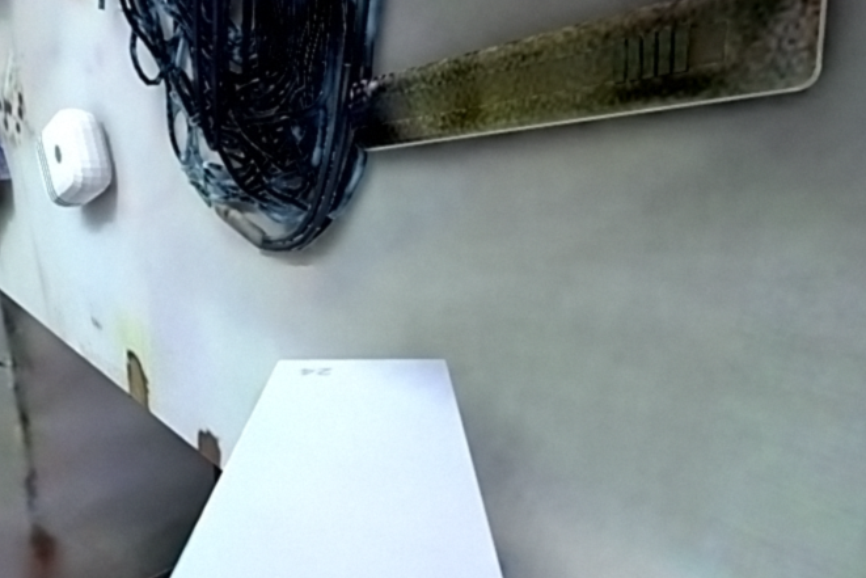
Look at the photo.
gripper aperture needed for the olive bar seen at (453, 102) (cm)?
Roughly 2.1 cm.
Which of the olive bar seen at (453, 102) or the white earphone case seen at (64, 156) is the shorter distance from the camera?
The olive bar.
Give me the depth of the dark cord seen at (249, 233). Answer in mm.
Roughly 230 mm.
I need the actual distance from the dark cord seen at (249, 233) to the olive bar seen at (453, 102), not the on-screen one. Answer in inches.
Roughly 4.4 in.
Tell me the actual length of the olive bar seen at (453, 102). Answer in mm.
Roughly 114 mm.
